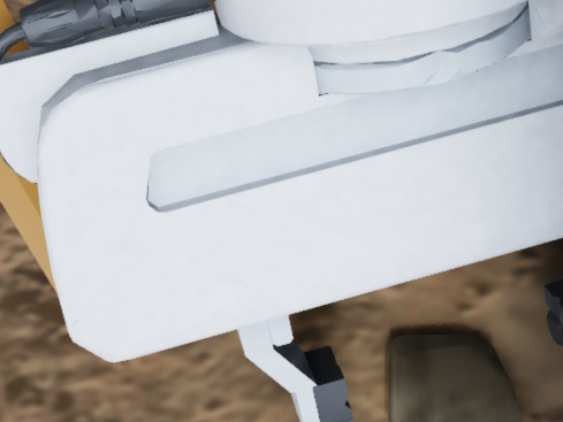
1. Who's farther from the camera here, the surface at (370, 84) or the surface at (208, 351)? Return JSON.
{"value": "surface at (208, 351)"}
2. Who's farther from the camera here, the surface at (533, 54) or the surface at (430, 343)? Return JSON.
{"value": "surface at (430, 343)"}
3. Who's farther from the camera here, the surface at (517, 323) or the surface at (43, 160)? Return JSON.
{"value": "surface at (517, 323)"}
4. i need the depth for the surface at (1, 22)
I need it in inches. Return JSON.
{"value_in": 11.8}
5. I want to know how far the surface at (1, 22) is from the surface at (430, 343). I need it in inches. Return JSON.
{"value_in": 6.4}
